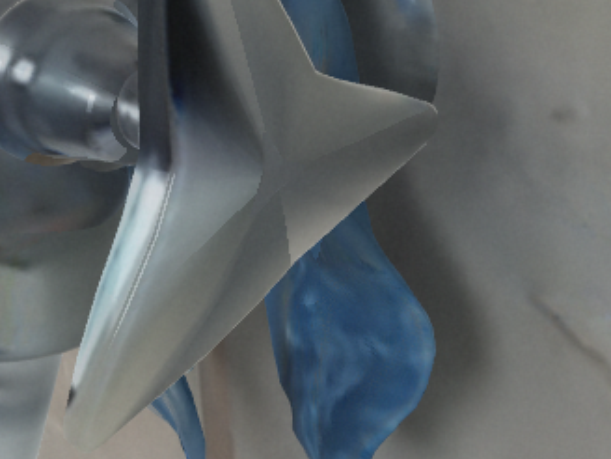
Query: Say the depth of the sink tap handle at (220,152). In inches, please. Digits only.
Result: 4.6
Query: What's the depth to the point at (276,120) in inches? Digits only.
Result: 4.7
Query: What's the z-distance of the blue cloth at (349,377) from the camera in inches? Digits only.
Result: 7.1
